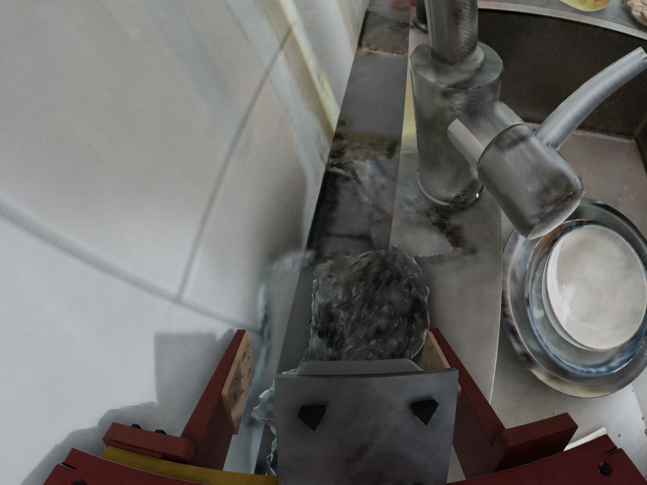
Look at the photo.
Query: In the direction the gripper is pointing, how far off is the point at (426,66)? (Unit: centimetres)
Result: Looks like 2.3 cm.
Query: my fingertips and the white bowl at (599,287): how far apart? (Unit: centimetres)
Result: My estimate: 33.6 cm.
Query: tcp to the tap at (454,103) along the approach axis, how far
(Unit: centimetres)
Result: 1.7 cm.
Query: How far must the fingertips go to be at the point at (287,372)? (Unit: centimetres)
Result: Roughly 3.3 cm.
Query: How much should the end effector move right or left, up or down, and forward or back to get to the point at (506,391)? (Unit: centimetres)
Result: 19.4 cm to the right, 15.4 cm down and 11.5 cm forward in the hand's frame.
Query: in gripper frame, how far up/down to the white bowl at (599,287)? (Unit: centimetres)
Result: The gripper's vertical error to the white bowl at (599,287), expressed in its own frame, is 4.1 cm down.
